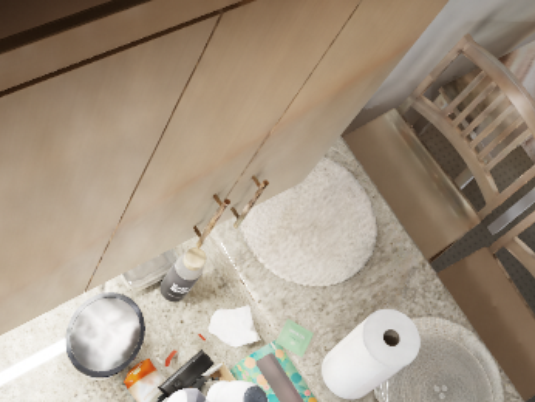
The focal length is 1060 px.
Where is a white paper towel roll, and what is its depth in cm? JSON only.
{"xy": [345, 365], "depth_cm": 252.0}
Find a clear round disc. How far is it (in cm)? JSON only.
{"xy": [422, 398], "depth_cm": 270.3}
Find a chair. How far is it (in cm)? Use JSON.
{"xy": [495, 308], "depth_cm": 331.9}
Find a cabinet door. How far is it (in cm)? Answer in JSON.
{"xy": [73, 195], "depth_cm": 148.1}
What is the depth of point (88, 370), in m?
2.386
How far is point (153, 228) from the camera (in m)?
1.890
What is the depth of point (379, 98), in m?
3.475
